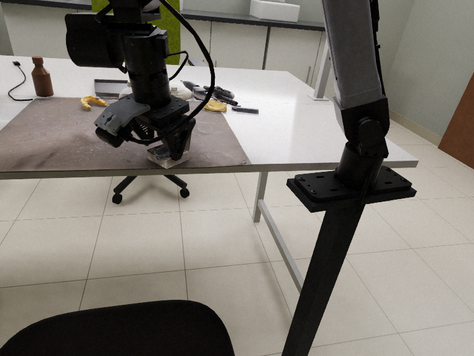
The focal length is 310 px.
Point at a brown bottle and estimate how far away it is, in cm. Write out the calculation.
Pixel: (44, 86)
Opposite edges: (36, 56), (45, 96)
Size in pixels = √((45 - 36)² + (96 - 56)²) = 41 px
Actual size ≈ 9.6 cm
Depth = focal length × actual size / size in pixels = 310 × 9.6 / 41 = 72.6 cm
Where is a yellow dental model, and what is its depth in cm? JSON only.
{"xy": [101, 102], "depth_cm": 76.3}
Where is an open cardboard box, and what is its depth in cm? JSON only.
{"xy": [168, 162], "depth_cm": 53.8}
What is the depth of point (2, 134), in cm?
59.3
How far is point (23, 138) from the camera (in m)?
0.586
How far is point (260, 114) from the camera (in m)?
0.846
